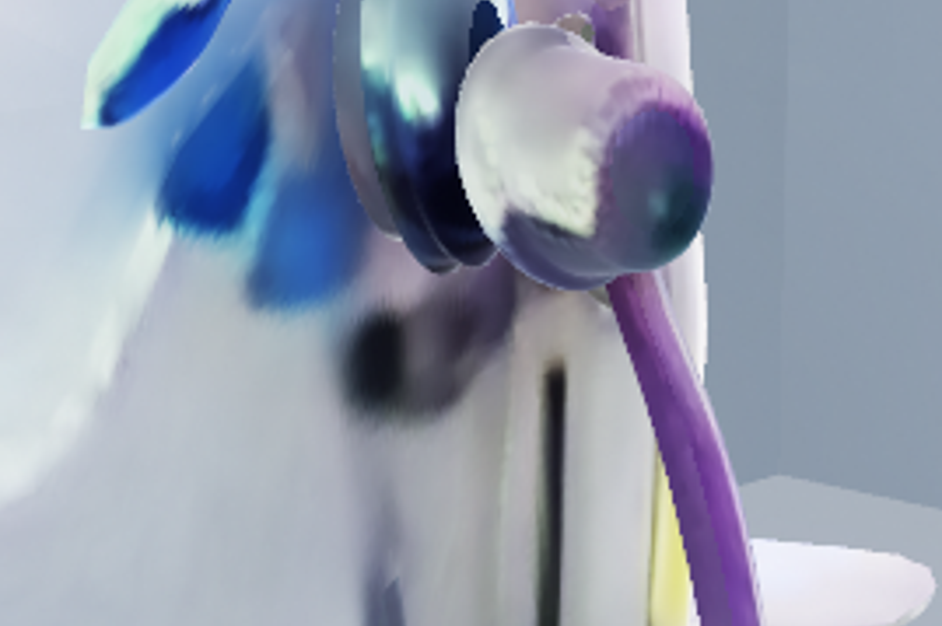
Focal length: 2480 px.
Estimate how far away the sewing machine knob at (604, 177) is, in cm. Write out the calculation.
Actual size ≈ 2.7 cm
Edges: (455, 114), (704, 220)
Size in the image = √((704 - 455)² + (220 - 114)²) = 271 px
Distance from the camera = focal length × actual size / size in the image = 2480 × 2.7 / 271 = 24.7 cm
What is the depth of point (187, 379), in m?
0.235
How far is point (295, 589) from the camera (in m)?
0.243
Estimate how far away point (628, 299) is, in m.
0.268
